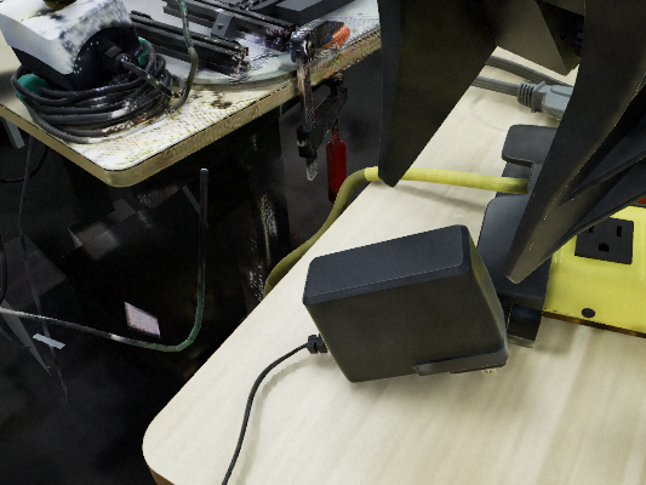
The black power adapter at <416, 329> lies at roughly 26 cm from the camera.
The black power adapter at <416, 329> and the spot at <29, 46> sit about 41 cm from each other.
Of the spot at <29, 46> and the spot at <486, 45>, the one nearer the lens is the spot at <486, 45>.
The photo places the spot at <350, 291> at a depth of 25 cm.
